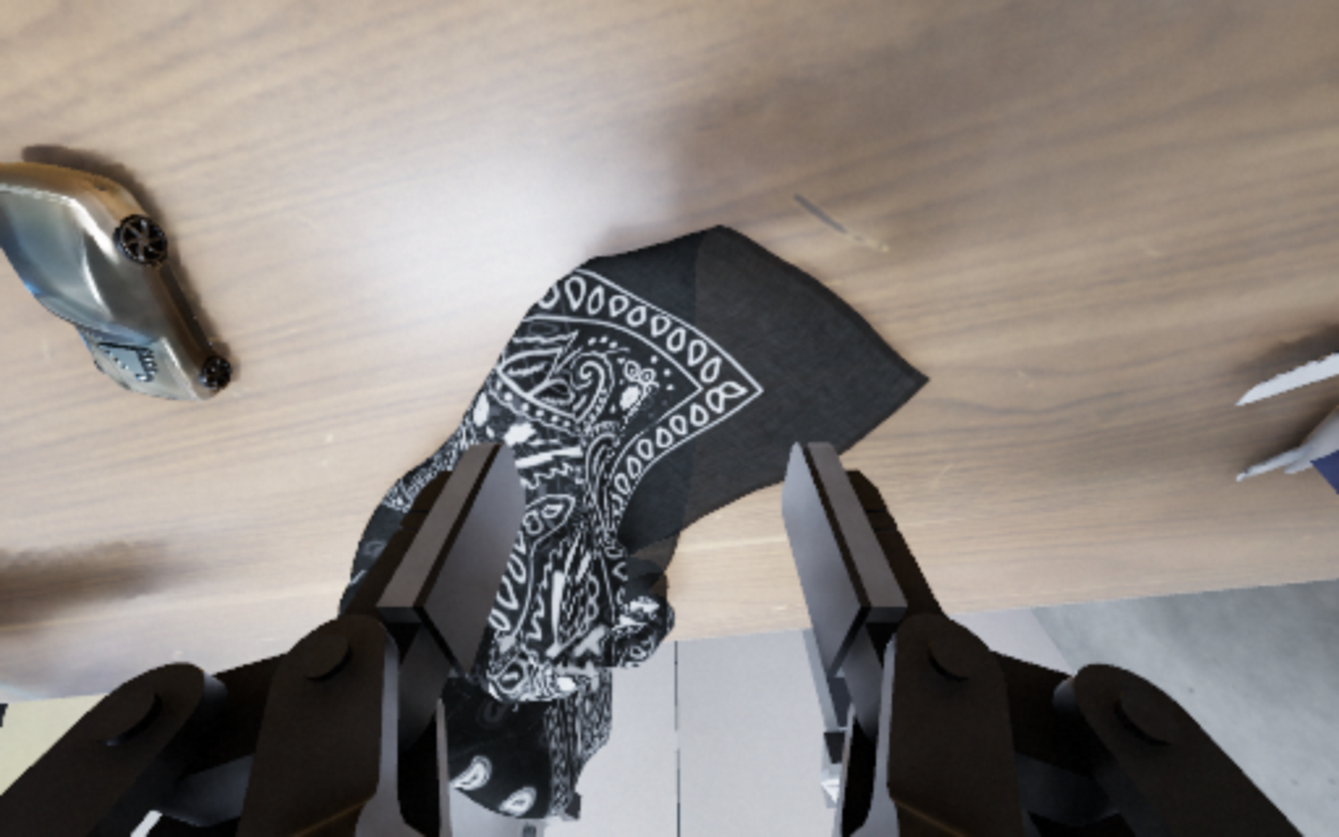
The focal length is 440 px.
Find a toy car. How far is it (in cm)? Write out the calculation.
Position in the image: (69, 262)
Edge pixels: (64, 318), (161, 232)
Size in the image = sqrt((161 - 64)^2 + (318 - 232)^2) = 130 px
Physical size: about 3.9 cm
Depth = focal length * physical size / size in the image = 440 * 3.9 / 130 = 13.2 cm
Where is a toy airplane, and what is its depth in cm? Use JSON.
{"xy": [1324, 456], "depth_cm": 19.2}
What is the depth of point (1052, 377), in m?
0.18
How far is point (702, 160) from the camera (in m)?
0.13
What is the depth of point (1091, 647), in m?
0.84
